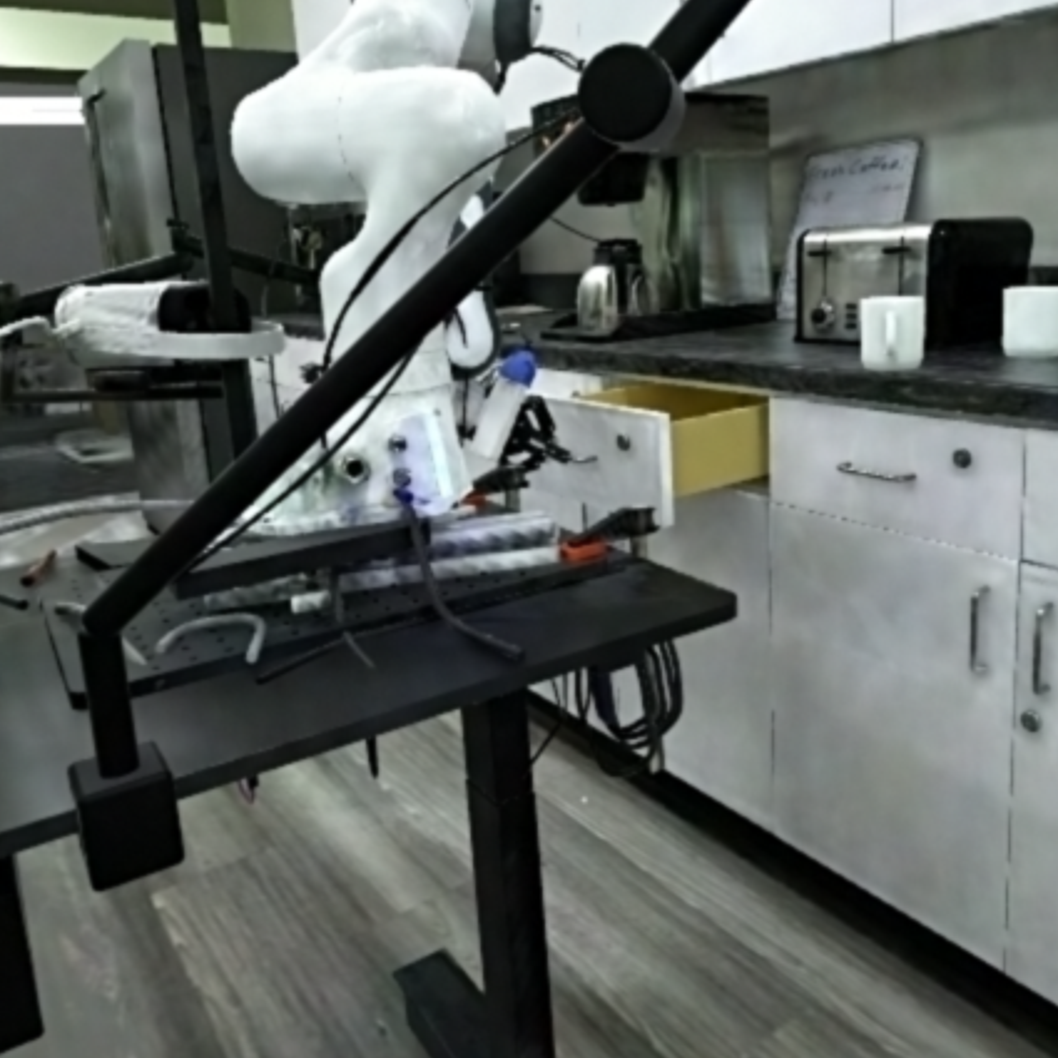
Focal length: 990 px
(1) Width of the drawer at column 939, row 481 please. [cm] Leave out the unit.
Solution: 16
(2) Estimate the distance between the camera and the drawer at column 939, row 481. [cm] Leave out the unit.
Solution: 124
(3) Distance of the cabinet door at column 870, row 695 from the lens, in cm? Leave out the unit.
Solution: 139
